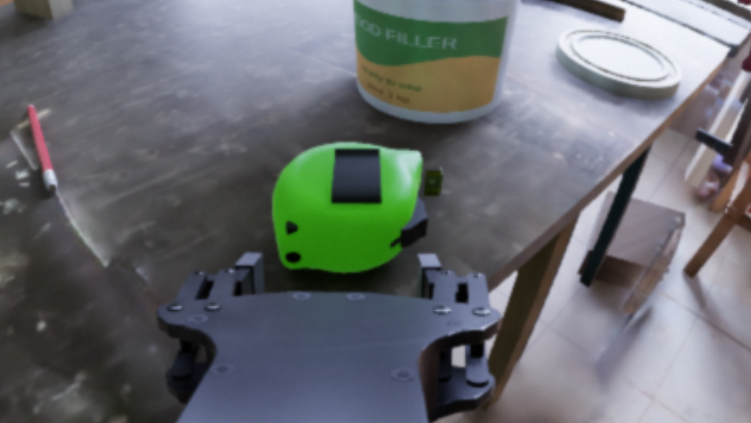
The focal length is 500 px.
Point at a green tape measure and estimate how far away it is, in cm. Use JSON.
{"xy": [334, 212], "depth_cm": 19.6}
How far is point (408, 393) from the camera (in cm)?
8.6
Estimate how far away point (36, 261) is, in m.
0.21
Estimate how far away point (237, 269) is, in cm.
17.6
